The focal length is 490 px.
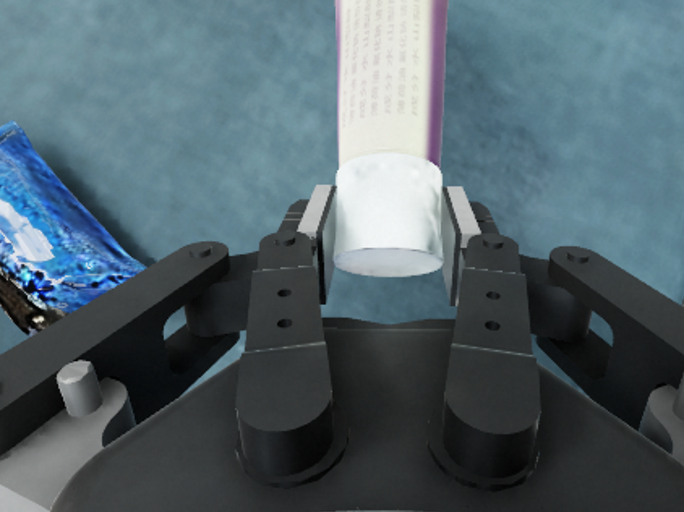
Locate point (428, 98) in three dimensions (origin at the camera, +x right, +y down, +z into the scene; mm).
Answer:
(29, -51, 150)

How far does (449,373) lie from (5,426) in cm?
6.4

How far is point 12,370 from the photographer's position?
0.271 ft

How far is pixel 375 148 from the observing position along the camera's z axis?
0.143 m

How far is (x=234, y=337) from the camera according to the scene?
0.401 ft

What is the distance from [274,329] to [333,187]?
0.260 feet

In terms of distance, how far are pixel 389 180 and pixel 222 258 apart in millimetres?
53

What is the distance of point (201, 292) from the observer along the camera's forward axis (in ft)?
0.354

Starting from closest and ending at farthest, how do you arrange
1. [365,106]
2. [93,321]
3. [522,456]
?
[522,456], [93,321], [365,106]

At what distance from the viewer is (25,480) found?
7.4 centimetres

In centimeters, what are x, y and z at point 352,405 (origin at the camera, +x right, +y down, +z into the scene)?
(0.2, 2.2, 7.3)

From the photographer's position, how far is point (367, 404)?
7.3 cm

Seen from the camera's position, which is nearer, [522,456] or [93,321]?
[522,456]

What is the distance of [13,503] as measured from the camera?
0.245 feet

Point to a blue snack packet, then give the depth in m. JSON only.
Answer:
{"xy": [44, 253], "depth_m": 0.209}

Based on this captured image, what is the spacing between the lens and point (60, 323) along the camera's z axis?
0.093 m

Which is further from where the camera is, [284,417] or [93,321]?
[93,321]

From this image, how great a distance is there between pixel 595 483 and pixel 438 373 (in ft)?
0.085
